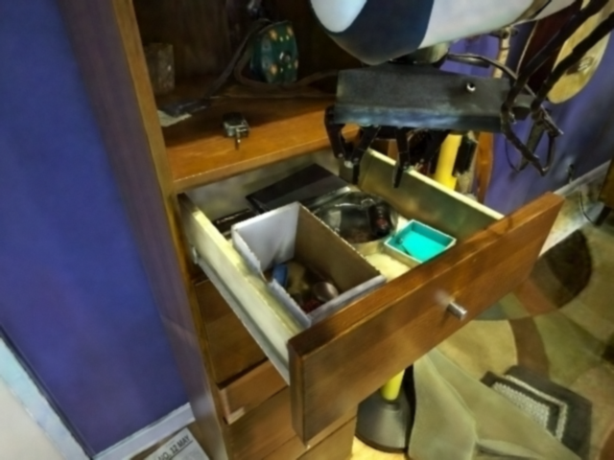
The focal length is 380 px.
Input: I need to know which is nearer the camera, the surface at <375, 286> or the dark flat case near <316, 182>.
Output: surface at <375, 286>
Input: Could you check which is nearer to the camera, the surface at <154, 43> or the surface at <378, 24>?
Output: surface at <378, 24>
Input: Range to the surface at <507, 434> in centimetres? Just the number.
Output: 122.1
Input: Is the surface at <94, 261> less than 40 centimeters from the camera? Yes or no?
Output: no
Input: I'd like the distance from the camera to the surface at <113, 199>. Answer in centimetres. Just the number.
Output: 78.9
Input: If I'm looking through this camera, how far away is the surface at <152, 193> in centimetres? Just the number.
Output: 46.1
